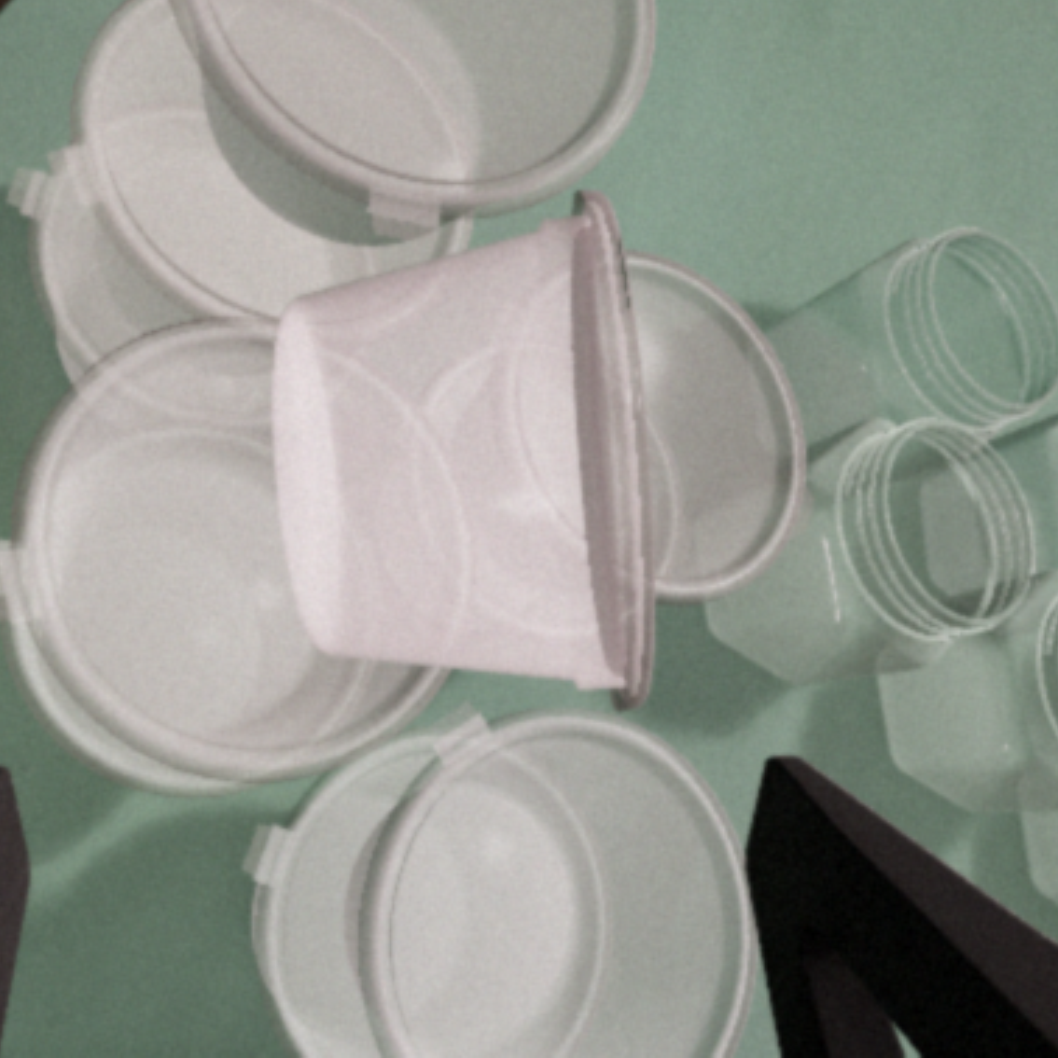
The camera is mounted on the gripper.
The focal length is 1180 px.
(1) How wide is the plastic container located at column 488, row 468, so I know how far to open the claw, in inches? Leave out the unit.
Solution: 1.8
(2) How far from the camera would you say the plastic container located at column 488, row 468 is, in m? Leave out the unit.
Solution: 0.139
